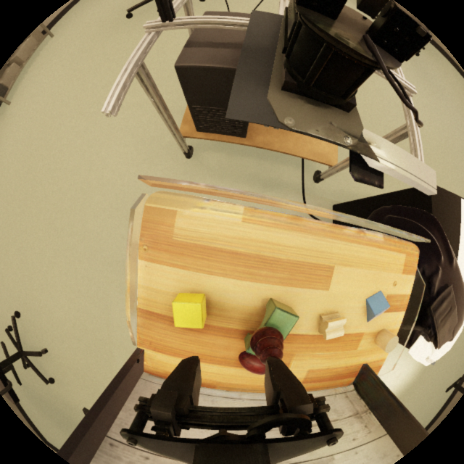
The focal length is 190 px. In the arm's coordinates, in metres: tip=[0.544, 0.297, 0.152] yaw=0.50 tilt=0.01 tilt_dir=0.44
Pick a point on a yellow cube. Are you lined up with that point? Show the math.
Yellow cube: pixel (194, 314)
Spot straight below the gripper: (231, 312)
Offset right in the image ≈ -0.036 m
Offset up in the image ≈ 0.012 m
Image right, in the arm's axes = (cos(yaw), sin(yaw)) = (cos(0.50), sin(0.50)) = (0.878, 0.479)
Image up, in the arm's axes = (-sin(yaw), cos(yaw)) = (-0.479, 0.878)
Move = offset right × image right + offset up × image up = -0.036 × (0.878, 0.479) + 0.012 × (-0.479, 0.878) = (-0.037, -0.007) m
Target = tip + move = (0.544, 0.297) + (-0.037, -0.007) = (0.507, 0.290) m
Distance to move = √((-0.037)² + (-0.007)²) = 0.038 m
Lined up (within 0.02 m)? 0.038 ≥ 0.02, so no
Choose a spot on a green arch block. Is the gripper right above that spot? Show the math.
Green arch block: pixel (278, 309)
Spot straight below the gripper: (231, 312)
Offset right in the image ≈ 0.044 m
Offset up in the image ≈ 0.014 m
Image right, in the arm's axes = (cos(yaw), sin(yaw)) = (cos(0.50), sin(0.50)) = (0.878, 0.479)
Image up, in the arm's axes = (-sin(yaw), cos(yaw)) = (-0.479, 0.878)
Move = offset right × image right + offset up × image up = 0.044 × (0.878, 0.479) + 0.014 × (-0.479, 0.878) = (0.032, 0.033) m
Target = tip + move = (0.544, 0.297) + (0.032, 0.033) = (0.576, 0.330) m
Distance to move = √(0.032² + 0.033²) = 0.046 m
Lined up (within 0.02 m)? 0.046 ≥ 0.02, so no
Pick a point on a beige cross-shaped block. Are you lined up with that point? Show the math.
Beige cross-shaped block: pixel (335, 325)
Spot straight below the gripper: (231, 312)
Offset right in the image ≈ 0.116 m
Offset up in the image ≈ -0.015 m
Image right, in the arm's axes = (cos(yaw), sin(yaw)) = (cos(0.50), sin(0.50)) = (0.878, 0.479)
Image up, in the arm's axes = (-sin(yaw), cos(yaw)) = (-0.479, 0.878)
Move = offset right × image right + offset up × image up = 0.116 × (0.878, 0.479) + (-0.015) × (-0.479, 0.878) = (0.109, 0.042) m
Target = tip + move = (0.544, 0.297) + (0.109, 0.042) = (0.653, 0.339) m
Distance to move = √(0.109² + 0.042²) = 0.117 m
Lined up (within 0.02 m)? 0.117 ≥ 0.02, so no
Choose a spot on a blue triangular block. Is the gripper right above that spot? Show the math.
Blue triangular block: pixel (379, 307)
Spot straight below the gripper: (231, 312)
Offset right in the image ≈ 0.193 m
Offset up in the image ≈ -0.008 m (as if seen from straight overhead; perspective puts the point's pixel above the landing spot)
Image right, in the arm's axes = (cos(yaw), sin(yaw)) = (cos(0.50), sin(0.50)) = (0.878, 0.479)
Image up, in the arm's axes = (-sin(yaw), cos(yaw)) = (-0.479, 0.878)
Move = offset right × image right + offset up × image up = 0.193 × (0.878, 0.479) + (-0.008) × (-0.479, 0.878) = (0.173, 0.085) m
Target = tip + move = (0.544, 0.297) + (0.173, 0.085) = (0.717, 0.382) m
Distance to move = √(0.173² + 0.085²) = 0.193 m
Lined up (within 0.02 m)? 0.193 ≥ 0.02, so no
